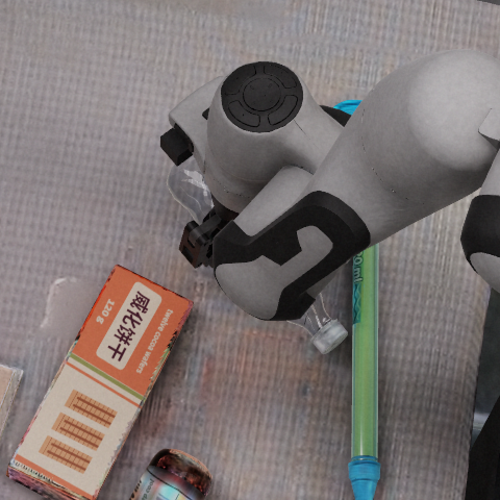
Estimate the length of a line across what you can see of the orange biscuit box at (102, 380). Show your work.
True span ≈ 23.1 cm
Opposite edges: (44, 496), (153, 282)
Span in the image = √((153 − 44)² + (496 − 282)²) = 240 px
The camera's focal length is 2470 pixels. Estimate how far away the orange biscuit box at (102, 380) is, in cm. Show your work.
Depth = focal length × true span / span in the image = 2470 × 23.1 / 240 = 237.7 cm
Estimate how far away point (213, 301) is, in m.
2.405
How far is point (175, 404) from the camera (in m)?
2.369
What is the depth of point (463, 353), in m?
2.397
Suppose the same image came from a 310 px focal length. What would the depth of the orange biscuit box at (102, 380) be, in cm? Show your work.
Depth = focal length × true span / span in the image = 310 × 23.1 / 240 = 29.8 cm
